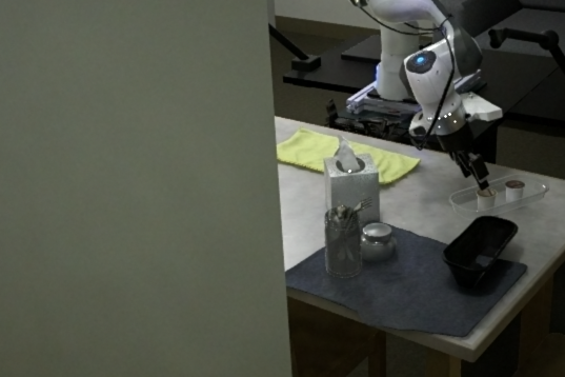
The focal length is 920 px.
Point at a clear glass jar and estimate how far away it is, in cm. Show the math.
Position in the image: (337, 257)
Endpoints: (325, 244), (361, 244)
Apparent size = 361 − 325 = 36 px
Physical size ≈ 7.7 cm
Distance = focal length × physical size ÷ apparent size = 920 × 7.7 ÷ 36 = 196.8 cm
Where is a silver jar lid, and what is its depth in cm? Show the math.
Position in the image: (378, 236)
Endpoints: (362, 232), (392, 232)
Apparent size = 392 − 362 = 30 px
Physical size ≈ 6.2 cm
Distance = focal length × physical size ÷ apparent size = 920 × 6.2 ÷ 30 = 190.1 cm
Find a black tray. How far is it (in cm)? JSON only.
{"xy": [486, 237], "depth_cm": 201.7}
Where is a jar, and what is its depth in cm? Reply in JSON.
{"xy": [388, 246], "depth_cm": 197.9}
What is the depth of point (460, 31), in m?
2.05
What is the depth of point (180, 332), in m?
1.86
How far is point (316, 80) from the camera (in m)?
3.15
